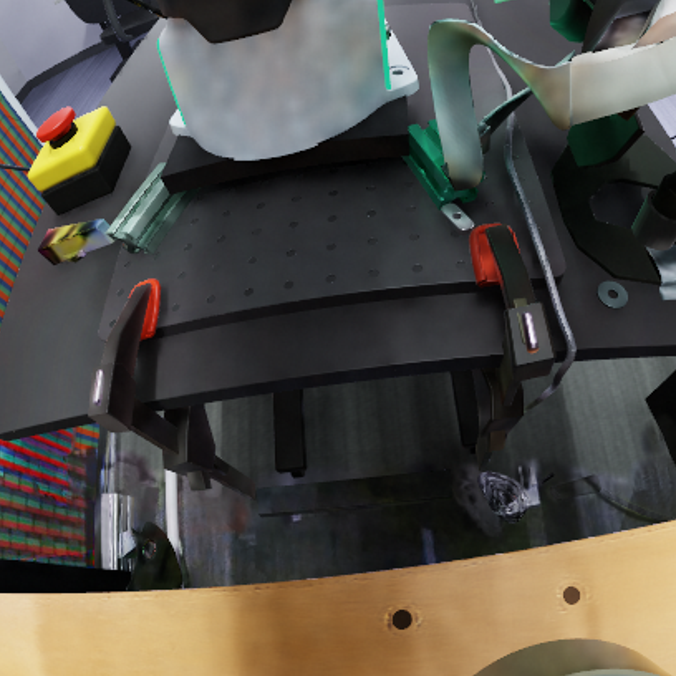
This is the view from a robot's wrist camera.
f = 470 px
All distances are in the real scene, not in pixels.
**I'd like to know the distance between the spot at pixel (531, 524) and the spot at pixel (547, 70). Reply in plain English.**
Best guess: 39.4 in.

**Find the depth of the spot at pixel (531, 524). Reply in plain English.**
Maybe 36.8 in.

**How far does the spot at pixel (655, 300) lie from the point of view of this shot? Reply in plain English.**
Looks like 10.1 in.

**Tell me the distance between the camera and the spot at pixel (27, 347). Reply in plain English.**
Looks like 13.6 in.

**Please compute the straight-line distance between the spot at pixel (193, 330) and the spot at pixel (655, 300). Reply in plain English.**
The distance is about 11.8 in.

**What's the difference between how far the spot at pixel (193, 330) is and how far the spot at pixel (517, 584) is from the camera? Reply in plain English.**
Approximately 5.0 in.

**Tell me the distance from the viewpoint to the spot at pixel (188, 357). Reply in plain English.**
Somewhere near 11.7 in.

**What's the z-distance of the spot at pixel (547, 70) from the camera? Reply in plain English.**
The camera is 6.4 in from the spot at pixel (547, 70).

